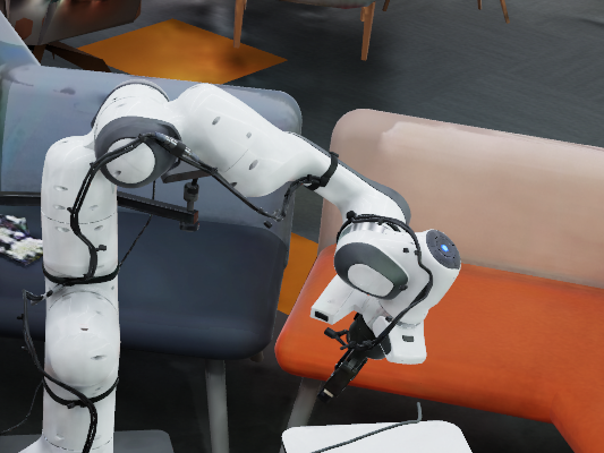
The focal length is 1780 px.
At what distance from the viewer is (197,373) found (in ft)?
15.782

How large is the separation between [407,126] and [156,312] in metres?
0.804

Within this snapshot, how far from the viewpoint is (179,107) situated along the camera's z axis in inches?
99.13

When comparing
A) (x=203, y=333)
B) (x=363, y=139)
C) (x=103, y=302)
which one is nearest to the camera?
(x=103, y=302)

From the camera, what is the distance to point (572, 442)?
3.907 m

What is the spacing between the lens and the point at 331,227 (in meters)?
4.563

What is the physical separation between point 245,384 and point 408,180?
750mm

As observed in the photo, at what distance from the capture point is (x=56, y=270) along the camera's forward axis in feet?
8.567

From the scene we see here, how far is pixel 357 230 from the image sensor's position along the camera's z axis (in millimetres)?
2625

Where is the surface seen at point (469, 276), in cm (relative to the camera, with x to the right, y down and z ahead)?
(41.9, 12.6, 445.4)

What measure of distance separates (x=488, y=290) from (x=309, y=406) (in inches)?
21.11

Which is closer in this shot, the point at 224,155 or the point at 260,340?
the point at 224,155

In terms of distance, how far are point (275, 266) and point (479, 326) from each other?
0.582m

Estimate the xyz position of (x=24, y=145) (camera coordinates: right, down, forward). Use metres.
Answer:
(-0.714, -0.208, 4.580)

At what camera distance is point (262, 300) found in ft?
14.143

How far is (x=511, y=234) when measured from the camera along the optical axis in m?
4.462

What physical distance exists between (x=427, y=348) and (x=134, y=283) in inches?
28.71

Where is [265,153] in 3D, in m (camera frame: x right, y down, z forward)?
(-0.051, -0.104, 2.529)

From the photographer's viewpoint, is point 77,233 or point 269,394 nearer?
point 77,233

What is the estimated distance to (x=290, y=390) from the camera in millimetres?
4776

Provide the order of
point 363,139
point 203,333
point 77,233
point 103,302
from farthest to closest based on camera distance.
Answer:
point 363,139, point 203,333, point 103,302, point 77,233

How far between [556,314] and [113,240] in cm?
193.2

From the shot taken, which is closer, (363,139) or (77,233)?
(77,233)
